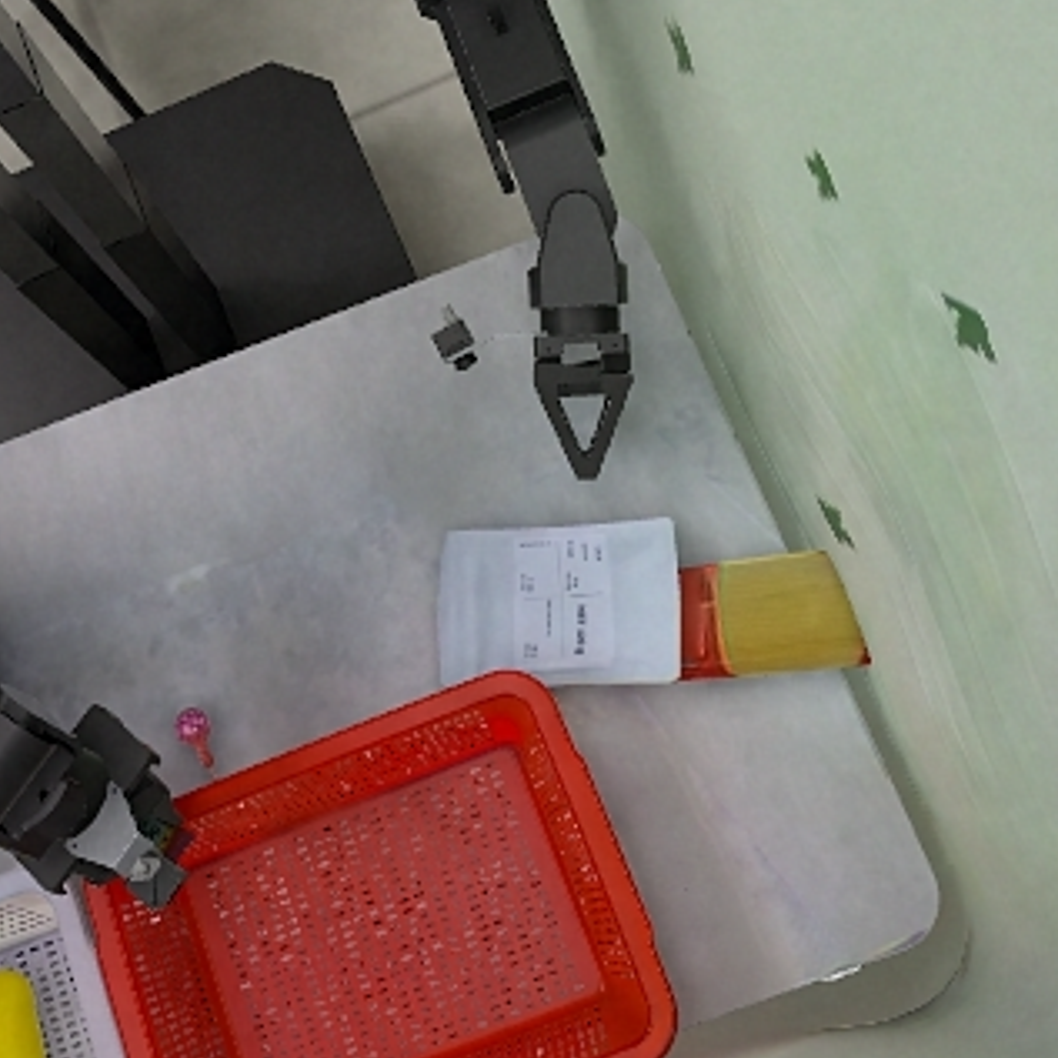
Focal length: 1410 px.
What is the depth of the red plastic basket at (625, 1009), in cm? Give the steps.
True span ≈ 35.7 cm
Opposite edges: (123, 1046), (622, 851)
Apparent span = √((622 − 123)² + (1046 − 851)²) = 536 px
Distance = focal length × true span ÷ apparent span = 1410 × 35.7 ÷ 536 = 93.9 cm
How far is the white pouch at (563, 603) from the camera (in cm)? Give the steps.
True span ≈ 18.3 cm
Opposite edges: (437, 608), (680, 600)
Apparent span = √((680 − 437)² + (608 − 600)²) = 243 px
Distance = focal length × true span ÷ apparent span = 1410 × 18.3 ÷ 243 = 106.2 cm
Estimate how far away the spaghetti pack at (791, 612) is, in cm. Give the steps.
True span ≈ 12.3 cm
Opposite edges: (680, 622), (853, 607)
Apparent span = √((853 − 680)² + (622 − 607)²) = 174 px
Distance = focal length × true span ÷ apparent span = 1410 × 12.3 ÷ 174 = 99.7 cm
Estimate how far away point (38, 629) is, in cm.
113.6
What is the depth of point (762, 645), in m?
1.026
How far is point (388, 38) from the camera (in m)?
2.068
